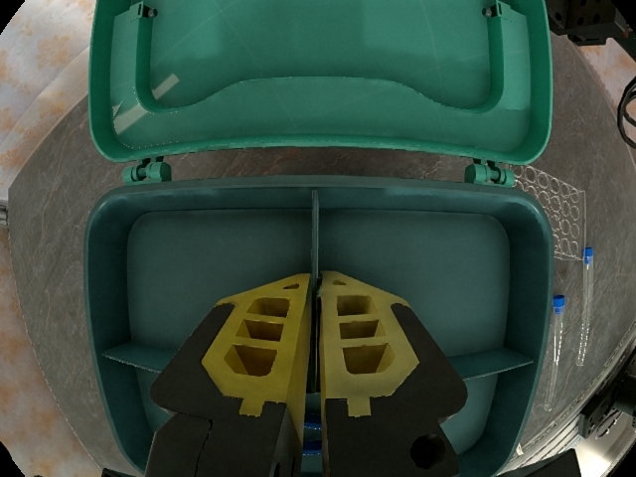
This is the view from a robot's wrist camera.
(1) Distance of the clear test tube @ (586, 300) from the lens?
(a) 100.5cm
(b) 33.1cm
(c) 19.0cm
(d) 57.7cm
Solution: c
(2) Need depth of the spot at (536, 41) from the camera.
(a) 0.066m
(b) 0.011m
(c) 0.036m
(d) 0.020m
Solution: a
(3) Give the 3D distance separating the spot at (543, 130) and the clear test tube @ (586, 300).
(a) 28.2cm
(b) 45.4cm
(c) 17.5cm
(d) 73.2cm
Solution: a
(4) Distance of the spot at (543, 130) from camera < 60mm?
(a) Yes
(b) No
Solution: b
